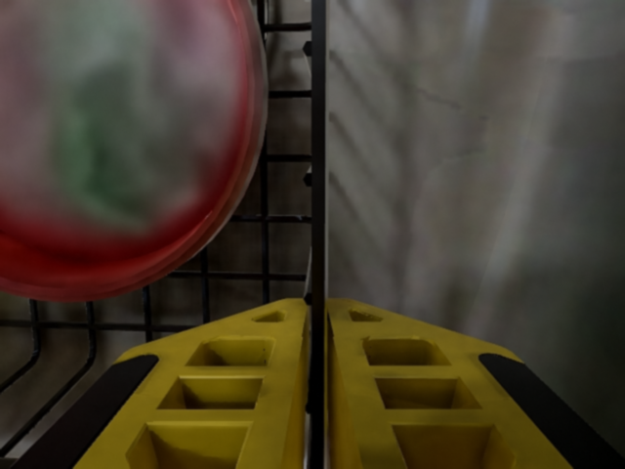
[request] the camera and the black wire basket at pixel <315, 392> less than 0.2 m apart? Yes or no?
[reply] Yes.
[request] Say whether pixel <156, 166> sits closer to the lens than pixel <403, 376> does. Yes or no?
[reply] No.
[request] What depth would a depth sensor at the camera report for pixel <14, 81>?
[reply] ~0.144 m.
[request] Is pixel <74, 48> more in the foreground than pixel <323, 145>? Yes or no?
[reply] No.
[request] What's the z-distance of pixel <78, 161> from the camera?
[reply] ~0.147 m.
